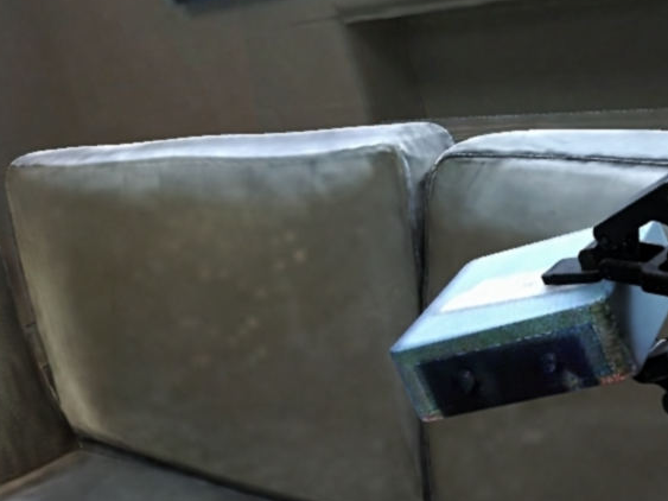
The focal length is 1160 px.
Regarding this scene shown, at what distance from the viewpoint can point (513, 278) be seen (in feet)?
2.063

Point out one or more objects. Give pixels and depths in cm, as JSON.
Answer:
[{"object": "light blue box", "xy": [443, 355], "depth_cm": 58.9}]

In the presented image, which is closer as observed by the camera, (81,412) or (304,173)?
(304,173)

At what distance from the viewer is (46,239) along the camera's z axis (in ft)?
6.112

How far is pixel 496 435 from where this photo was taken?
1255 millimetres

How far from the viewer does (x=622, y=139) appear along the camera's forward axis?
3.945 ft

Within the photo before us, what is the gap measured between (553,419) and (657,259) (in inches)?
26.47

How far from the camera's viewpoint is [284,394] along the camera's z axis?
1.505m

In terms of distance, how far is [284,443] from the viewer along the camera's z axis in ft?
5.001

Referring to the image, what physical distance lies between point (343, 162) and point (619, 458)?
504 millimetres

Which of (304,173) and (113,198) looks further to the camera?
(113,198)

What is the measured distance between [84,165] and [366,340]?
628 millimetres

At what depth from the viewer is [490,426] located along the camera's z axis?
126.1 cm

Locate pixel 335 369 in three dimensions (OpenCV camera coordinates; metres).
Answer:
(0.001, 0.148, 1.442)

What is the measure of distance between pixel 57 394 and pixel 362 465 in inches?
31.23

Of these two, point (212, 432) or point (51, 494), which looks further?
point (51, 494)

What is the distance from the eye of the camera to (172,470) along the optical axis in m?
1.784

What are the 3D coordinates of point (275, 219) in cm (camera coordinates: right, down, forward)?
(-7.5, -4.0, 149.0)
